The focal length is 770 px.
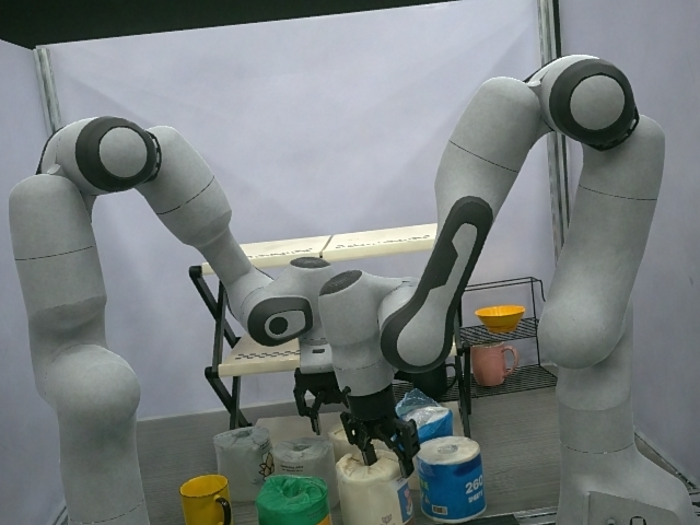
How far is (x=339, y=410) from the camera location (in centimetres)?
185.7

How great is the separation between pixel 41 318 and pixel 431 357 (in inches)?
21.16

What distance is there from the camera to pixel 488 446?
1.552m

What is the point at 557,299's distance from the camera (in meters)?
1.071

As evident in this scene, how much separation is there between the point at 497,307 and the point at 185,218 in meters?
1.003

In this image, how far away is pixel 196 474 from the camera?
1588mm

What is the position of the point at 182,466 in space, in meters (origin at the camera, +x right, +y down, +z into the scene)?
(-0.358, 0.435, 1.636)

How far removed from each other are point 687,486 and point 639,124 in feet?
2.142

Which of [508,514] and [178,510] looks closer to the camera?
[508,514]

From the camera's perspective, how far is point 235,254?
133.8 cm

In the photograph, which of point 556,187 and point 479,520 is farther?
point 556,187

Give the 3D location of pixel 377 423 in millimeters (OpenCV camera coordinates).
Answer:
(44, 253, 1203)

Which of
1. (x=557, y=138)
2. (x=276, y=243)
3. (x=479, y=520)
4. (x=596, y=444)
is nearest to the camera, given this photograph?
(x=596, y=444)

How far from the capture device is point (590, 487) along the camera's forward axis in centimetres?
113.4

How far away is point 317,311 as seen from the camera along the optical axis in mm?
1304

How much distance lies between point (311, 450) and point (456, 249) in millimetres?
513

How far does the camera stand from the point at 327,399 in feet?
4.597

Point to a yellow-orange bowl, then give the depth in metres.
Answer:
(493, 322), 1.835 metres
